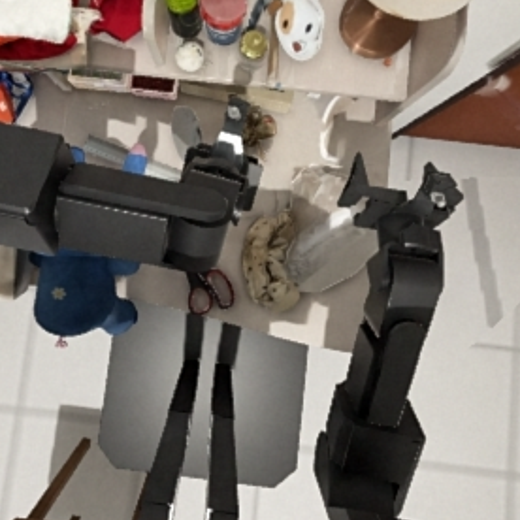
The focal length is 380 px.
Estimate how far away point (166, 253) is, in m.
0.390
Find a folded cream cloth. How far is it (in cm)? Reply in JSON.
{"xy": [81, 31], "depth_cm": 57.1}
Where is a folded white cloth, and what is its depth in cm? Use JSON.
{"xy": [25, 8], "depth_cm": 49.2}
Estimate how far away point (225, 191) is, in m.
0.396
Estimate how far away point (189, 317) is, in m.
1.182
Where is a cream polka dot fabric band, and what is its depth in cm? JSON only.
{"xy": [266, 289], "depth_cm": 67.6}
